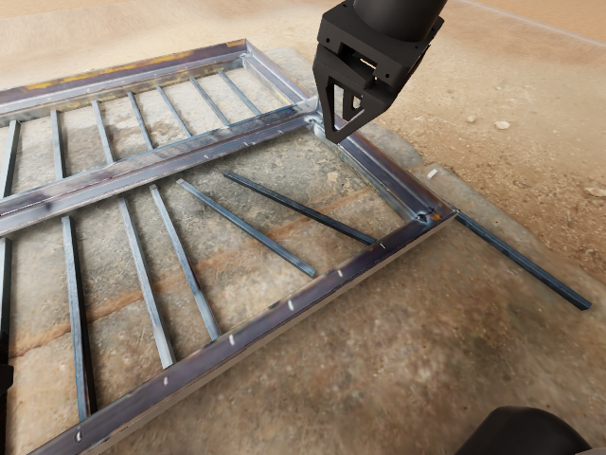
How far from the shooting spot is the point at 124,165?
1.310ft

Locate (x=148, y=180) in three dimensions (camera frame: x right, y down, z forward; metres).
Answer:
(-0.259, -0.078, 0.404)

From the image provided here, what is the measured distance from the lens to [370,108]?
0.185 meters

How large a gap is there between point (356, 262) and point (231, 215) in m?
0.207

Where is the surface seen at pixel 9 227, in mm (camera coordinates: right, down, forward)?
(-420, -1, 346)

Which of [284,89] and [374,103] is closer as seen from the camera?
[374,103]

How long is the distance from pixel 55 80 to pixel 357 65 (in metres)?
0.718

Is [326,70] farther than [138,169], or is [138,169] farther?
[138,169]

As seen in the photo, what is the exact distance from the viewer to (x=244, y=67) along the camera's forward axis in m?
0.691

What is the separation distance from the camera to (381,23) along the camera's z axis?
0.155 metres

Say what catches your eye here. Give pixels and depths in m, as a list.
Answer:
- grey metal bar (136, 256): 0.344 m

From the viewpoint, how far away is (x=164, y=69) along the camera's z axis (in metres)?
0.622

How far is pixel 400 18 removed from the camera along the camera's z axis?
0.150m

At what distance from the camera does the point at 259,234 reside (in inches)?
14.53

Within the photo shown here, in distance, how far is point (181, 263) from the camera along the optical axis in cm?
34.0

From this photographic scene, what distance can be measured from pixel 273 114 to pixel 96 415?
19.53 inches

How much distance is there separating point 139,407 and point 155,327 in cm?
8.1
